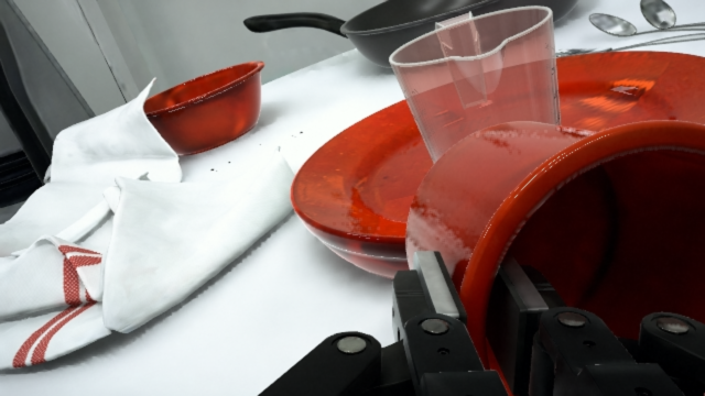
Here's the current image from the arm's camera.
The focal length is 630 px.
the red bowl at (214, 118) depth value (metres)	0.657
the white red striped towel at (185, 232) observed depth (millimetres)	407
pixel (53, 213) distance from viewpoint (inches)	21.6
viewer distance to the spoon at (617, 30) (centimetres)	57.2
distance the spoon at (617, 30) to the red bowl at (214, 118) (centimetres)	40.3
